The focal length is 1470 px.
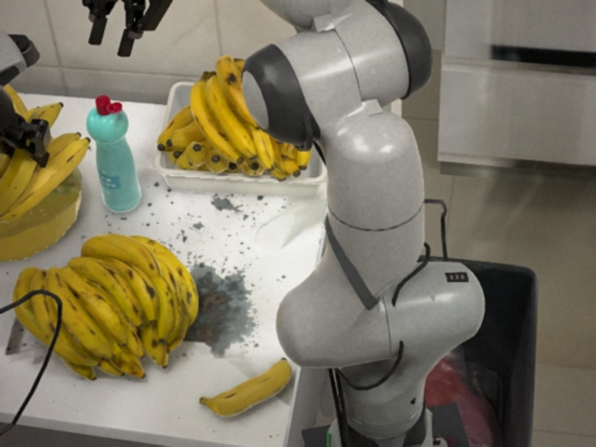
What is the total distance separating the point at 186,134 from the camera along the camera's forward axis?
2380 millimetres

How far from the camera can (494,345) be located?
284.8cm

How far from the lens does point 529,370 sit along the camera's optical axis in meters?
2.550

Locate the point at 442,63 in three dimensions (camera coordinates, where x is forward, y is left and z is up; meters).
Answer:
(3.285, -0.324, 0.357)

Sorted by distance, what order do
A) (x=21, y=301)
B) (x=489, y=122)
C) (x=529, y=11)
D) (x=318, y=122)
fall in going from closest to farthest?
(x=318, y=122) → (x=21, y=301) → (x=529, y=11) → (x=489, y=122)

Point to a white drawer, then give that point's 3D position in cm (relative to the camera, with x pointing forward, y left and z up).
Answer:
(502, 101), at (331.4, -46.1, 27.4)

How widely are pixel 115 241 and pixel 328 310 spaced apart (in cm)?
54.8

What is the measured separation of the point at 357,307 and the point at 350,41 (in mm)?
316

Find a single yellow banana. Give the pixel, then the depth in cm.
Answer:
[248, 392], 212.2 cm

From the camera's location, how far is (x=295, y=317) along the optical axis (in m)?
1.745

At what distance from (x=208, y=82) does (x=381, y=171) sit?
0.805m

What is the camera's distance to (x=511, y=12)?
312.7 cm

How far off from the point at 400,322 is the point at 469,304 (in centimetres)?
8.7

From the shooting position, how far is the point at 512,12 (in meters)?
3.127

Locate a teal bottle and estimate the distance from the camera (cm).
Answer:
(112,180), 234.7 cm

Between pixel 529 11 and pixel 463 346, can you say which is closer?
pixel 463 346

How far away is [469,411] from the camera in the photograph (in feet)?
8.522

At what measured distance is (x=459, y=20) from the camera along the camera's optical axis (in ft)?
10.392

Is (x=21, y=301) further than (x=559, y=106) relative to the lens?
No

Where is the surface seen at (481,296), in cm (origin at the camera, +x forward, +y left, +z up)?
(178.0, -22.3, -8.9)
